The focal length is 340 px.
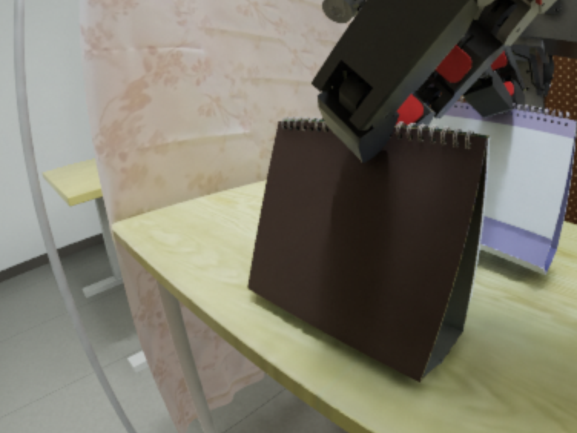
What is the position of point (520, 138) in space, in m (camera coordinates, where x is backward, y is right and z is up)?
(-0.318, 0.257, 0.093)

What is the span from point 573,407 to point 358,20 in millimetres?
290

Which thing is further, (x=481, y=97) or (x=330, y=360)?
(x=481, y=97)

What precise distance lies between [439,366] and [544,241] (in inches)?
7.85

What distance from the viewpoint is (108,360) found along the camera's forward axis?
1.24 metres

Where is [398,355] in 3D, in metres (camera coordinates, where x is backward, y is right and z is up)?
(-0.216, 0.076, -0.095)

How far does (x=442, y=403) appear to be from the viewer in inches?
7.66

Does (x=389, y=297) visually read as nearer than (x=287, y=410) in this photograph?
Yes

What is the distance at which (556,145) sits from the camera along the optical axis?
28.4 centimetres

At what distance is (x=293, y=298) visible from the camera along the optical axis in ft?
0.95

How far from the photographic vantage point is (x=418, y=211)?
21.6 centimetres

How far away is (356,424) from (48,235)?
647 millimetres

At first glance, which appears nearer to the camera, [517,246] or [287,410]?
[517,246]

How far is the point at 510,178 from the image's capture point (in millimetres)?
333

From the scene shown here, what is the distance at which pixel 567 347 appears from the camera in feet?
0.72

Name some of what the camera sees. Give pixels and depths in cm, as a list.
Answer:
- desk calendar [415, 235]: 21.6 cm

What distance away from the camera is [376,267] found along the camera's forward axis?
23.5 centimetres

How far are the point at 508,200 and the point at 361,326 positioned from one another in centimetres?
24.1
